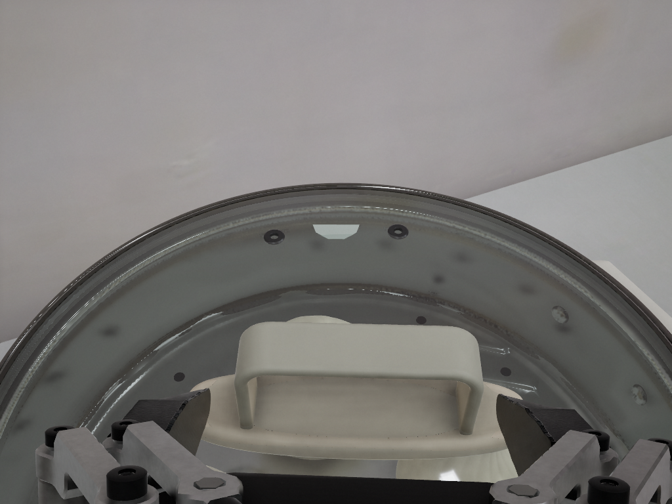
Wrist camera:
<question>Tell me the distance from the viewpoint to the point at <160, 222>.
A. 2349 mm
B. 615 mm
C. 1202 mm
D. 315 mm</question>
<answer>B</answer>
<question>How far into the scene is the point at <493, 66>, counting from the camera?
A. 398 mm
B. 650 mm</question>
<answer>B</answer>
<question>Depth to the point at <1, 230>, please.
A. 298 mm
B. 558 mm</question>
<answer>B</answer>
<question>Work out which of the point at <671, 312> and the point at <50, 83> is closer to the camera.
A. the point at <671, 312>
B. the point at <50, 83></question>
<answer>B</answer>
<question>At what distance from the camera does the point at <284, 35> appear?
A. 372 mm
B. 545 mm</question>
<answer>B</answer>
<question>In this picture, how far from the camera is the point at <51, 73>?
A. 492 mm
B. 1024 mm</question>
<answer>A</answer>
